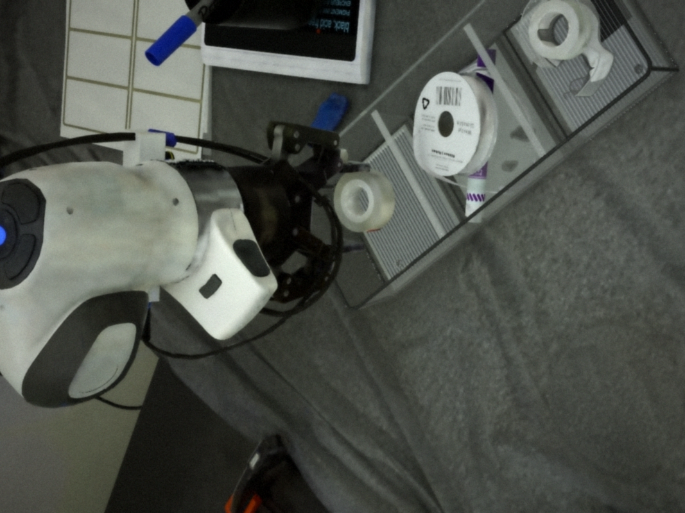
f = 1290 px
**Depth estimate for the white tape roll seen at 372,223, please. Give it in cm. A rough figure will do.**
109 centimetres

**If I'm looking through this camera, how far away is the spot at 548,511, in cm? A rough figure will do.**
102 centimetres

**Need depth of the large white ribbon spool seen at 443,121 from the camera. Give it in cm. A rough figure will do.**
103 centimetres

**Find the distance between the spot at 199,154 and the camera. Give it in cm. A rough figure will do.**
124 centimetres

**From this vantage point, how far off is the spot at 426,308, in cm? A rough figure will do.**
108 centimetres

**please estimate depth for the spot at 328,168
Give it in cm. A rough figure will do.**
102 centimetres

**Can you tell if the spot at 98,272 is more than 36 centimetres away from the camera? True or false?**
True

